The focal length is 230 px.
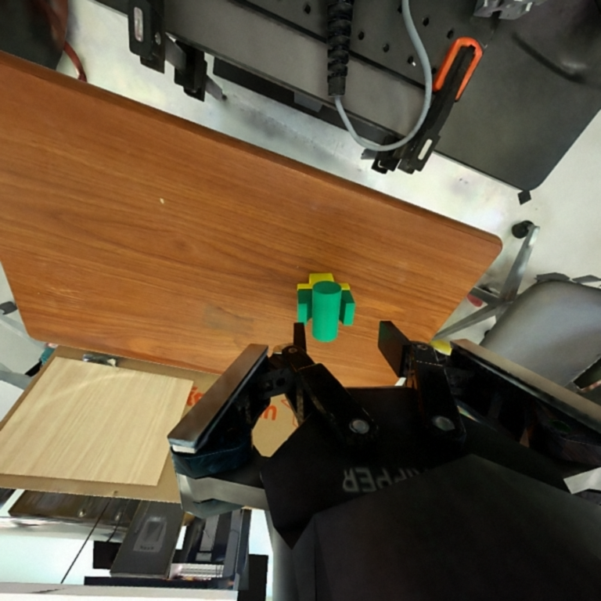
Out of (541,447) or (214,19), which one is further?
(214,19)

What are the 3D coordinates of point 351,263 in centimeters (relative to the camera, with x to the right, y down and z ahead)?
(6.6, -4.8, 30.0)

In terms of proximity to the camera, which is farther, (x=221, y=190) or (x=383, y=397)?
(x=221, y=190)

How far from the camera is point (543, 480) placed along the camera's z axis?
0.202 ft

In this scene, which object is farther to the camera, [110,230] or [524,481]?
[110,230]

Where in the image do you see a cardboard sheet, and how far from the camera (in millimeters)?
[124,490], 326 millimeters

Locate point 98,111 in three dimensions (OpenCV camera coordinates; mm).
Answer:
(-186, -174, 215)

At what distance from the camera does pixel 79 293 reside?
1.031ft

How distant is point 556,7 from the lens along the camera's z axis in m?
0.21

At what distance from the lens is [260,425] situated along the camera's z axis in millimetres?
422

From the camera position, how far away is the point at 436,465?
65 mm

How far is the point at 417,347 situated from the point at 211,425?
0.337 feet

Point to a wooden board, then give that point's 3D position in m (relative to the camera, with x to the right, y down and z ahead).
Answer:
[111, 419], at (-0.292, 0.184, 0.362)

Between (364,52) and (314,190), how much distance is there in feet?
0.41

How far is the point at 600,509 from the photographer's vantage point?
4.2 centimetres

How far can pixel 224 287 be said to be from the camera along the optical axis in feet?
1.03

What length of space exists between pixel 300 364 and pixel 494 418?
0.285 ft

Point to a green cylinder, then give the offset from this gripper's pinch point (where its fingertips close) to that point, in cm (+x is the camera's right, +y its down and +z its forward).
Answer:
(323, 293), offset (-0.7, -2.9, 5.4)

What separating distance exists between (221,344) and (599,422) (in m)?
0.37

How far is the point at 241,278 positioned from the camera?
309 mm
